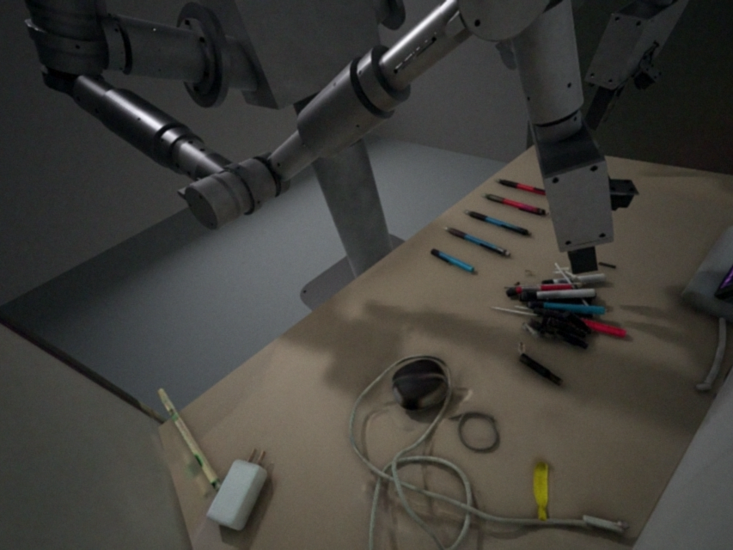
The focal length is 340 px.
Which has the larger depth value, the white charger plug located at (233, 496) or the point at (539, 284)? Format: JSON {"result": "point at (539, 284)"}
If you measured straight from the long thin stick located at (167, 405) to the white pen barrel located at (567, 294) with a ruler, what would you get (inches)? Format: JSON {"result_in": 22.5}
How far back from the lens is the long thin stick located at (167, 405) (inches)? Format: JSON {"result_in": 19.3}
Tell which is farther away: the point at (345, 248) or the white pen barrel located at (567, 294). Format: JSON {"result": "point at (345, 248)"}
